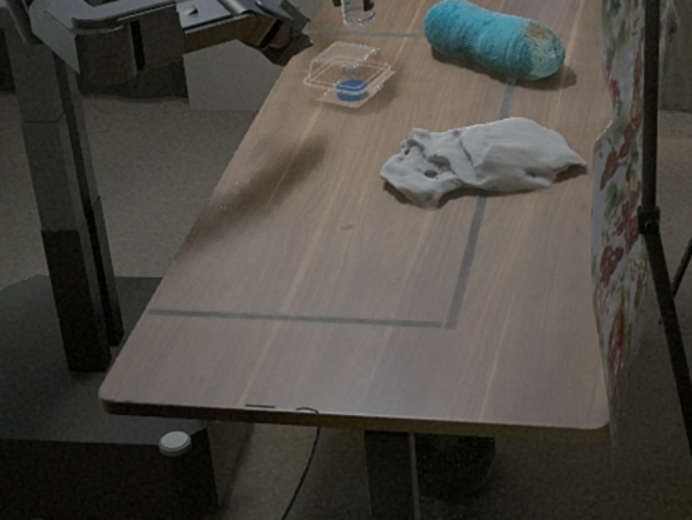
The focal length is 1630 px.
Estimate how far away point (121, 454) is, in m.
3.26
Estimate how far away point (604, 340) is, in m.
2.21
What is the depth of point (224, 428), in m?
3.41
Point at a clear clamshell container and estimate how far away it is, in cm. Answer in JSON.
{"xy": [353, 65], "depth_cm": 306.5}
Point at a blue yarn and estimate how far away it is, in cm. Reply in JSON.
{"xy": [462, 32], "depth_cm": 319.4}
